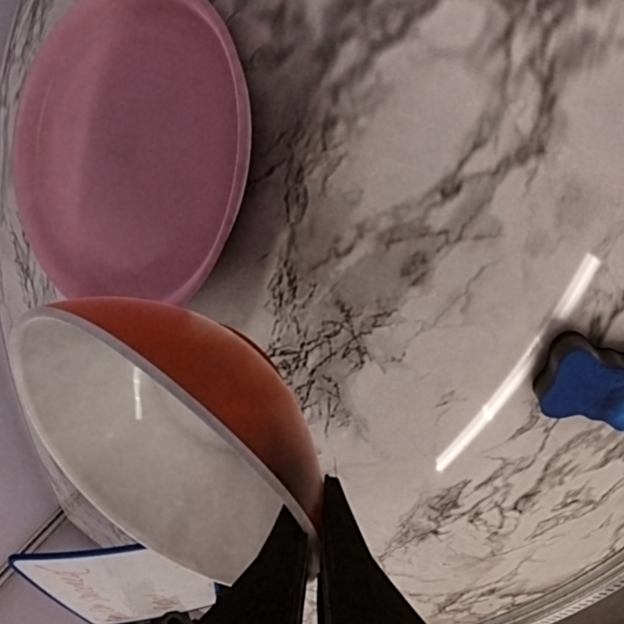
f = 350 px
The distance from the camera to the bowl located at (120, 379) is 127 mm.
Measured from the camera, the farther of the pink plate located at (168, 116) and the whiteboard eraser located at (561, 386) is the pink plate.
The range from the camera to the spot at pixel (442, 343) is 156 mm.
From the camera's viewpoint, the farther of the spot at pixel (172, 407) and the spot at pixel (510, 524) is the spot at pixel (510, 524).
